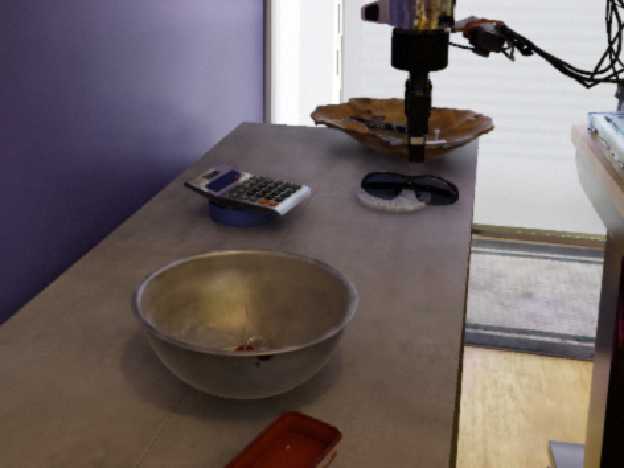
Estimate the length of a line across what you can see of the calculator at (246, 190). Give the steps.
Actual size ≈ 14.6 cm
Opposite edges: (197, 177), (297, 204)
Size in the image = √((297 − 197)² + (204 − 177)²) = 104 px
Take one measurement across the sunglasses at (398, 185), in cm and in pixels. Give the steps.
Actual size ≈ 13.5 cm
Opposite edges: (362, 181), (458, 193)
Size in the image = √((458 − 362)² + (193 − 181)²) = 97 px
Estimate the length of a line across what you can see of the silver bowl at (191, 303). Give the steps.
Actual size ≈ 17.2 cm
Opposite edges: (139, 323), (348, 323)
Size in the image = 348 − 139 = 209 px
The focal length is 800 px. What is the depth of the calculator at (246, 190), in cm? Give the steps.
Depth = focal length × actual size / size in the image = 800 × 14.6 / 104 = 112.3 cm
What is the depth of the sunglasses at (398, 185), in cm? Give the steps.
Depth = focal length × actual size / size in the image = 800 × 13.5 / 97 = 111.3 cm
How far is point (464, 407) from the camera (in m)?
1.899
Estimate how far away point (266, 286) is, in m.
0.791
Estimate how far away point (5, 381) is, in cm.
71.5
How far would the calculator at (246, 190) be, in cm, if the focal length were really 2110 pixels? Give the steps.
Depth = focal length × actual size / size in the image = 2110 × 14.6 / 104 = 296.2 cm
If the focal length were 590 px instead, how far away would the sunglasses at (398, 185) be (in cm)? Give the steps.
Depth = focal length × actual size / size in the image = 590 × 13.5 / 97 = 82.1 cm
